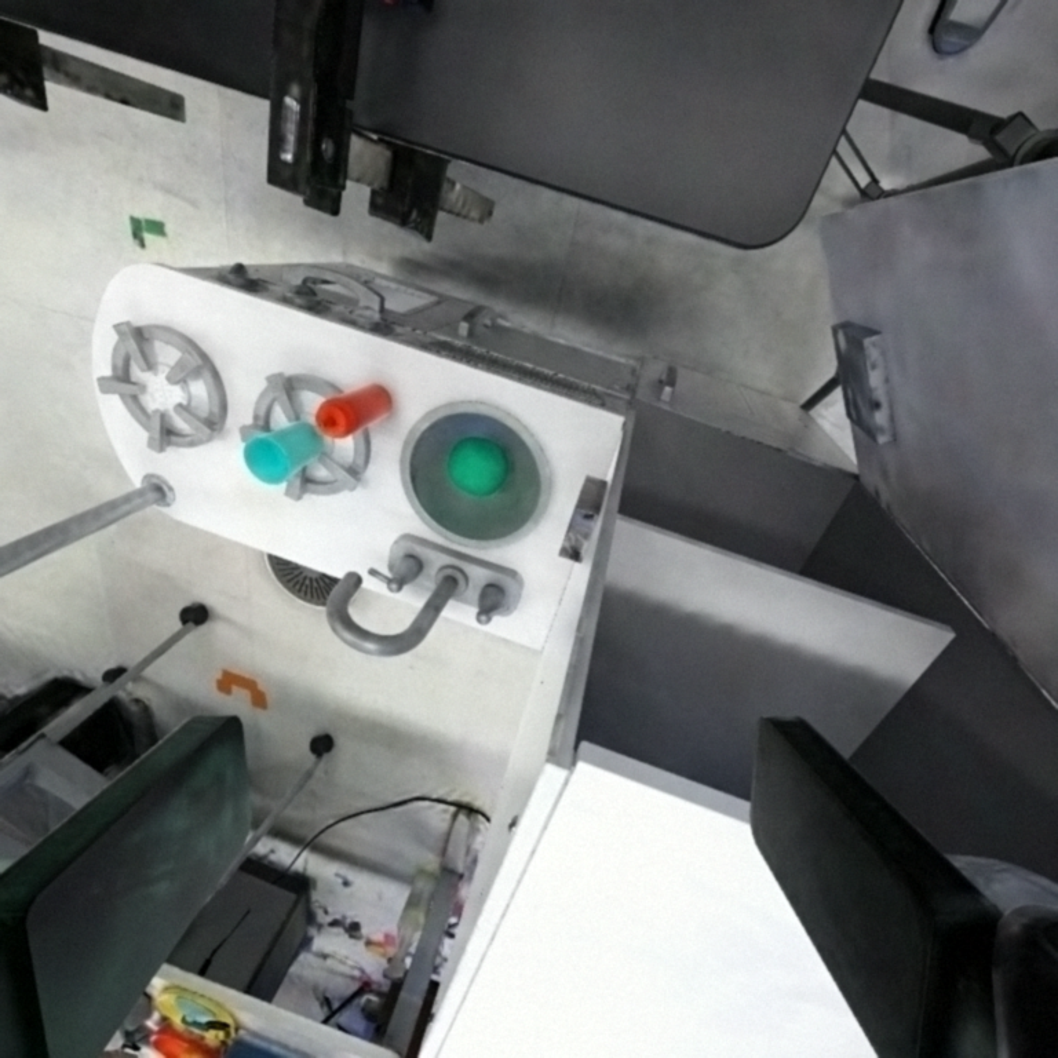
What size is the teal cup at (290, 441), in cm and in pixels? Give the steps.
Physical size ~ 7.6 cm
Opposite edges: (252, 472), (312, 425)
Size in pixels = sqrt((312 - 252)**2 + (472 - 425)**2) = 76 px
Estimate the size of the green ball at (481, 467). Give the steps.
Physical size ~ 6.6 cm
Opposite edges: (450, 452), (505, 479)
Size in pixels = sqrt((505 - 450)**2 + (479 - 452)**2) = 61 px
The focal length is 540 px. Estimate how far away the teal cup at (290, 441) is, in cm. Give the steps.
Distance = focal length * physical size / size in pixels = 540 * 7.6 / 76 = 54.0 cm
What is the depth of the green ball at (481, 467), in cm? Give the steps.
Distance = focal length * physical size / size in pixels = 540 * 6.6 / 61 = 58.4 cm
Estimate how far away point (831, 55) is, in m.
0.179
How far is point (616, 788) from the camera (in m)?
0.177
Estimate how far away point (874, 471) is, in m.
0.498
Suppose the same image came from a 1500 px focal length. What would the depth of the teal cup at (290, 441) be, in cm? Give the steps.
Distance = focal length * physical size / size in pixels = 1500 * 7.6 / 76 = 150.0 cm
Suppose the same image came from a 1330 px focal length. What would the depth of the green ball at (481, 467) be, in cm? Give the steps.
Distance = focal length * physical size / size in pixels = 1330 * 6.6 / 61 = 143.9 cm
